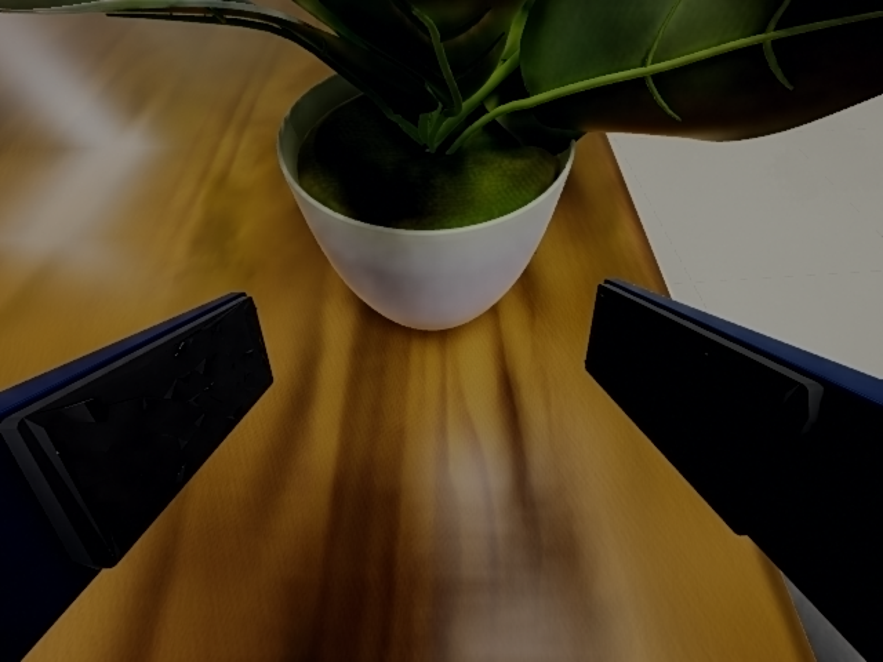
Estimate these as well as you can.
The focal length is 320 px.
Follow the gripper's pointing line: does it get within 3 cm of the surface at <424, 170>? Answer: nope
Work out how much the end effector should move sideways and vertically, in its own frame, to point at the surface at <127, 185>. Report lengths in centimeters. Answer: left: 20.5 cm, up: 4.3 cm
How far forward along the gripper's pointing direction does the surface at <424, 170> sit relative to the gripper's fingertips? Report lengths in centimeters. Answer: 3.2 cm
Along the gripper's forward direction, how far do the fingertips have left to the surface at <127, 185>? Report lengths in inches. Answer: 6.5 in
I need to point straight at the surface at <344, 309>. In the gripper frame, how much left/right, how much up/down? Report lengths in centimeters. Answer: left: 4.6 cm, down: 2.1 cm
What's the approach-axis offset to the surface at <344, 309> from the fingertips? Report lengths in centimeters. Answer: 8.6 cm
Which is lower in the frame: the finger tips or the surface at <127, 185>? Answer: the finger tips
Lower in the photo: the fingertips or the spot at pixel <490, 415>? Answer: the spot at pixel <490, 415>
